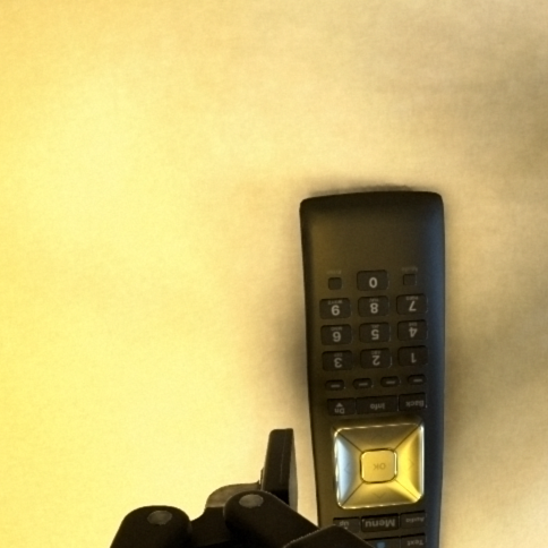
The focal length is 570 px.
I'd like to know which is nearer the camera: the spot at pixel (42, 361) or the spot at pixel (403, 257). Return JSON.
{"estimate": "spot at pixel (403, 257)"}

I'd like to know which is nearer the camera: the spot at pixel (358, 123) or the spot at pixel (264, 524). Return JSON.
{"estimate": "spot at pixel (264, 524)"}

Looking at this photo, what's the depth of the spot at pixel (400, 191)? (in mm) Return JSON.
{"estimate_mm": 191}

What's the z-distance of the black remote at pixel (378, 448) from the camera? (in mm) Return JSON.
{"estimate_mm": 194}

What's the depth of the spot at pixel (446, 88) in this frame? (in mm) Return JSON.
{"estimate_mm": 200}

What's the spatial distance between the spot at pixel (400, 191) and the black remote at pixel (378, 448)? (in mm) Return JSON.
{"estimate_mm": 91}

